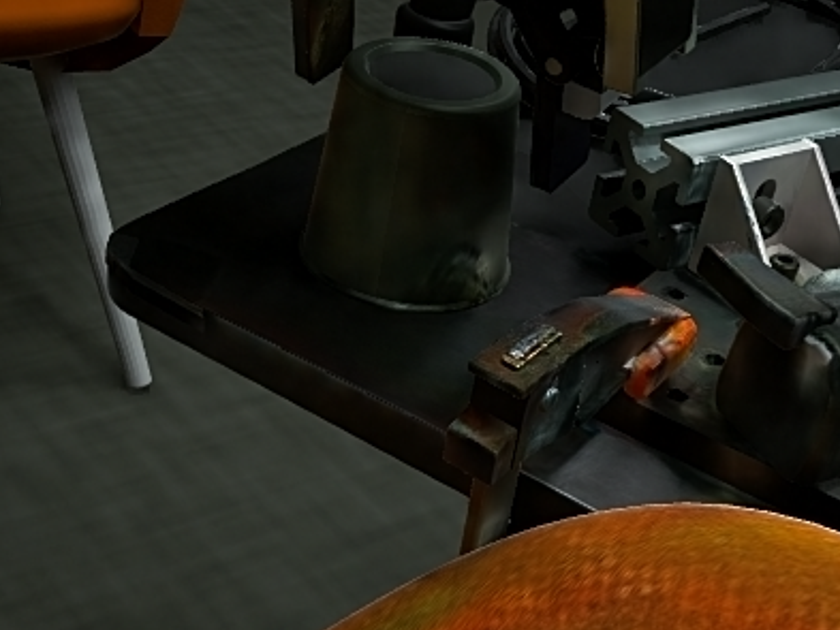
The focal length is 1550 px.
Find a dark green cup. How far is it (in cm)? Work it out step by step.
Location: (383, 174)
Endpoints: (391, 309), (457, 43)
Span in pixels = sqrt((457 - 391)^2 + (309 - 43)^2) = 274 px
Physical span: about 8.4 cm
Depth = focal length * physical span / span in pixels = 1550 * 8.4 / 274 = 47.5 cm
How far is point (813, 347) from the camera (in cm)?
38.8
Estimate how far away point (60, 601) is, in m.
1.431
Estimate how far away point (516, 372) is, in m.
0.364
